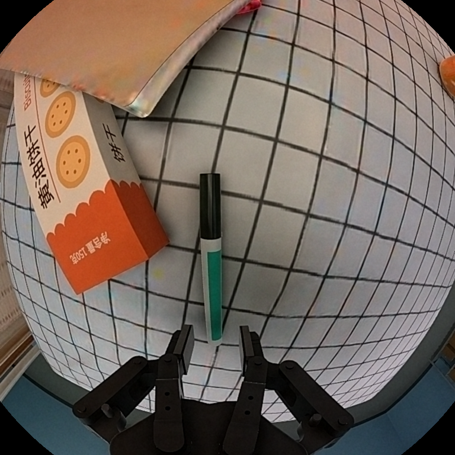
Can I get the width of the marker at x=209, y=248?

1.3 cm

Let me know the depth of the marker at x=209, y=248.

13.3 cm

